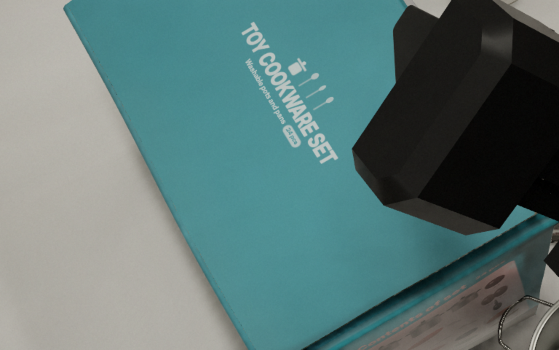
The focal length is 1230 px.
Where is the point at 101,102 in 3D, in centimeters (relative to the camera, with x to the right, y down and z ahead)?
(-11.8, -4.8, 81.4)

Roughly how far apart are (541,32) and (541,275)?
0.33 meters

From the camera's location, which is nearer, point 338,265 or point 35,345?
point 338,265

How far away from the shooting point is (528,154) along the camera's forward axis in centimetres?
33.5

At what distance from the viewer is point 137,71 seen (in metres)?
0.62

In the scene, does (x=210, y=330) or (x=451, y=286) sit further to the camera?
(x=210, y=330)

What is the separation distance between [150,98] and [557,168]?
0.30m

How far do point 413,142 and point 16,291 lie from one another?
490mm

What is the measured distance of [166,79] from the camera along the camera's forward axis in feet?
2.02

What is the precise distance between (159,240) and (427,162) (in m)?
0.46

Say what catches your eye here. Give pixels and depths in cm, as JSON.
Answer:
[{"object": "steel pot", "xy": [550, 336], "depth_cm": 67.4}]

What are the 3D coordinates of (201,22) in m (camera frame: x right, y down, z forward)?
(-0.039, -0.077, 0.621)

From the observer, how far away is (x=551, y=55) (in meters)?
0.33

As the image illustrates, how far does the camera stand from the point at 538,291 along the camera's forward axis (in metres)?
0.66

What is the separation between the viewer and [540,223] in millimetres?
564

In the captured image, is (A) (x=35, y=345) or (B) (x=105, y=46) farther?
(A) (x=35, y=345)

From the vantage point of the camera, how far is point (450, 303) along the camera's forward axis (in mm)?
585

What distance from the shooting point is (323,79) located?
1.954ft
